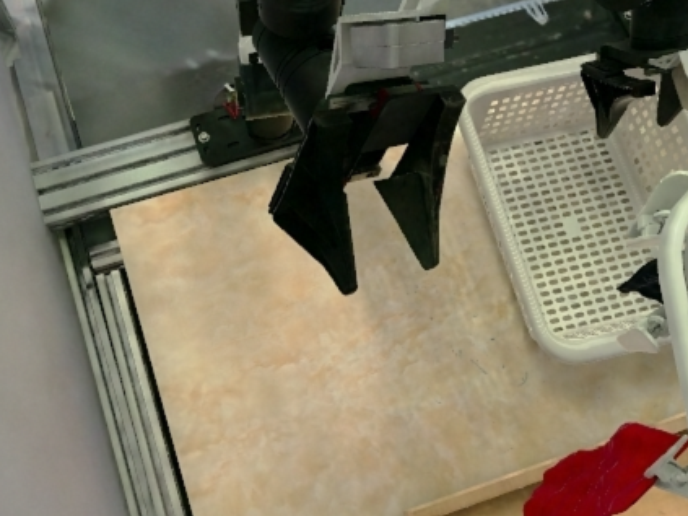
The distance from the camera to pixel (277, 222) is 0.489 m.
In terms of distance to the camera, between the white plastic basket near (576, 349) and the red sock near (561, 492) the larger belongs to the white plastic basket.
Seen from the camera, pixel (430, 244) lies at a depth of 0.502 m.
In terms of distance to the camera, between pixel (379, 31) and pixel (469, 228) the larger belongs to pixel (469, 228).
Pixel (10, 494) sits 0.442 m from the camera.
